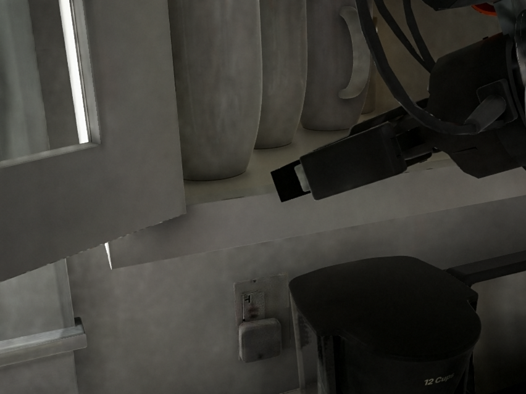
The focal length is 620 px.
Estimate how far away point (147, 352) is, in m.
0.815
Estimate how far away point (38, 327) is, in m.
0.724
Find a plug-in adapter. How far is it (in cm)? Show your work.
Position in the image: (268, 341)
Opposite edges: (239, 343), (281, 337)
Size in the image = sqrt((281 - 239)**2 + (343 - 337)**2) = 42 px
True size ~ 5.8 cm
Distance = focal length * true size / size in the image = 620 * 5.8 / 42 = 85.6 cm
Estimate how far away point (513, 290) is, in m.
0.859
